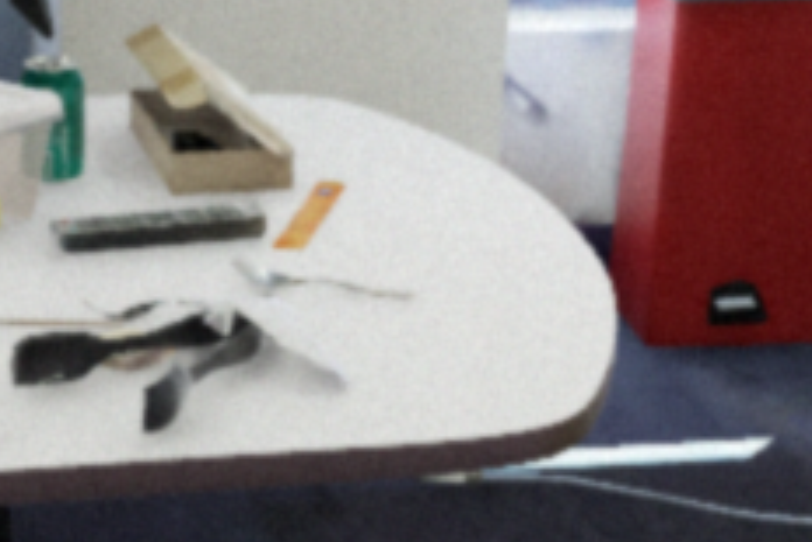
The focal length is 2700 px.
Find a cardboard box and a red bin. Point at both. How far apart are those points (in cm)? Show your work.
Cardboard box: pixel (229, 110), depth ≈ 266.4 cm
Red bin: pixel (712, 229), depth ≈ 443.7 cm
Offset in the image plane ≈ 85.6 cm
Depth offset = 443.7 - 266.4 = 177.3 cm
Distance = sqrt(offset in the image plane^2 + depth offset^2) = sqrt(85.6^2 + 177.3^2) = 196.9 cm
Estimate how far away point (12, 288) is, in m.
2.432
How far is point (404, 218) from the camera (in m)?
2.631
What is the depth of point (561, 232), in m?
2.589
